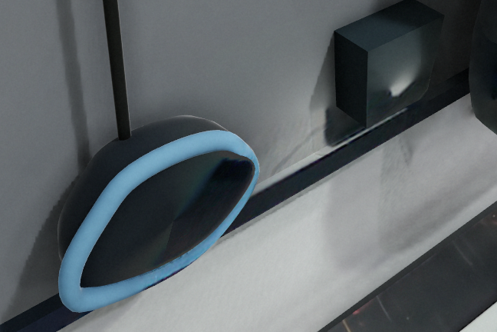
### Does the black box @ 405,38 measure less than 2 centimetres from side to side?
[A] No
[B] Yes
A

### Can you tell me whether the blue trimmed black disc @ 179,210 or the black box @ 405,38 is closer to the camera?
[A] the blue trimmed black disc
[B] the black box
A

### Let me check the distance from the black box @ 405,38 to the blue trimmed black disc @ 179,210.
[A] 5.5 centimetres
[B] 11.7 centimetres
B

